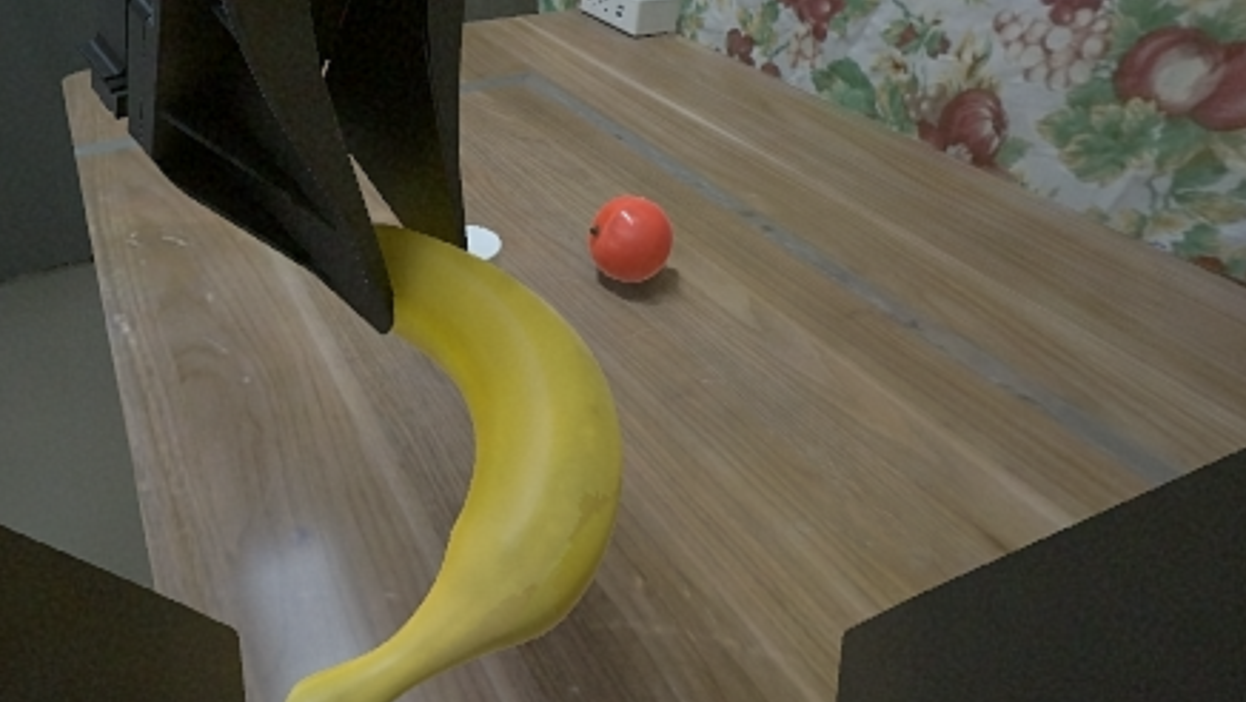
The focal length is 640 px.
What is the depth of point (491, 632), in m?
0.124
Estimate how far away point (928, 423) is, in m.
0.368
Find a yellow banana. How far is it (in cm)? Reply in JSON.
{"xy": [511, 537], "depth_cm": 12.7}
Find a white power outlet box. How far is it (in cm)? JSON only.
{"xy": [620, 12], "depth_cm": 86.2}
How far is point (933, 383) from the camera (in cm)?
39.2
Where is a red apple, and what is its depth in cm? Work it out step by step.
Position in the image: (631, 255)
Edge pixels: (601, 268), (661, 208)
Size in pixels = sqrt((661 - 601)**2 + (268 - 208)**2) = 85 px
Physical size ~ 5.5 cm
Depth = focal length * physical size / size in pixels = 640 * 5.5 / 85 = 41.4 cm
